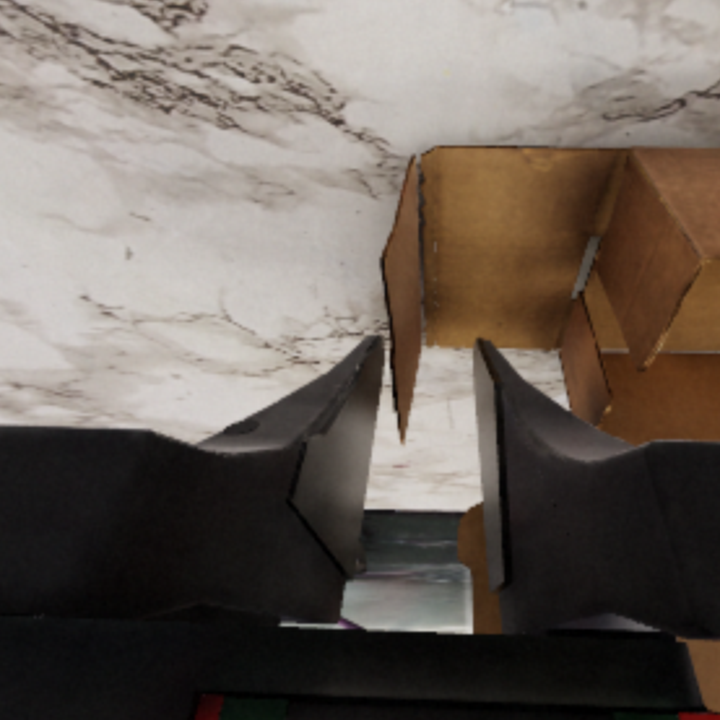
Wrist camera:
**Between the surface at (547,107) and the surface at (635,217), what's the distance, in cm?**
Approximately 4 centimeters.

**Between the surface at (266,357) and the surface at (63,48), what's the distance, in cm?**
Approximately 12 centimeters.

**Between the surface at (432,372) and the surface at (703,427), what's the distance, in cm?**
Approximately 11 centimeters.

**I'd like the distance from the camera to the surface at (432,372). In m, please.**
The depth is 0.21 meters.

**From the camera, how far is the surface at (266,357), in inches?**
Depth: 8 inches.

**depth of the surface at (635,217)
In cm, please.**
Roughly 10 centimeters from the viewpoint.

